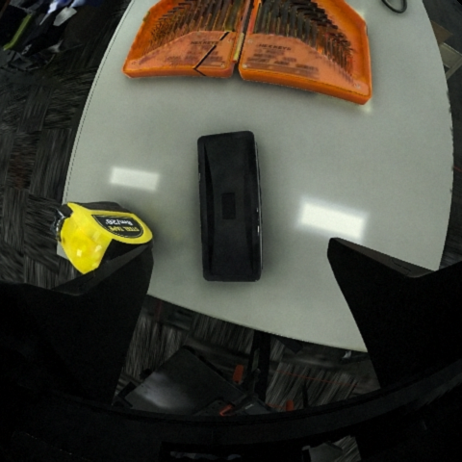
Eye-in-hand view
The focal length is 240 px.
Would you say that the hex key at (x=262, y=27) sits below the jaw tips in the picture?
No.

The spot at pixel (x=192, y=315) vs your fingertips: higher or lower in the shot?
Lower.

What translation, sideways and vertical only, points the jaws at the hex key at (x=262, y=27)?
Right by 3.4 centimeters and up by 17.9 centimeters.

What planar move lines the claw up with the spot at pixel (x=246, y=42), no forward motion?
Right by 1.7 centimeters and up by 15.6 centimeters.

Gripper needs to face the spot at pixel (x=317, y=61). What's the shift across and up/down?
Right by 8.2 centimeters and up by 13.5 centimeters.

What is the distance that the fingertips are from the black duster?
Around 8.1 centimeters.

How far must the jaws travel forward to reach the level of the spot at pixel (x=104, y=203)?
Around 10.7 centimeters.

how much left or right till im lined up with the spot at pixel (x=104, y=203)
Left by 12.3 centimeters.

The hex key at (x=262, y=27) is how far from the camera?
Around 17.8 centimeters.

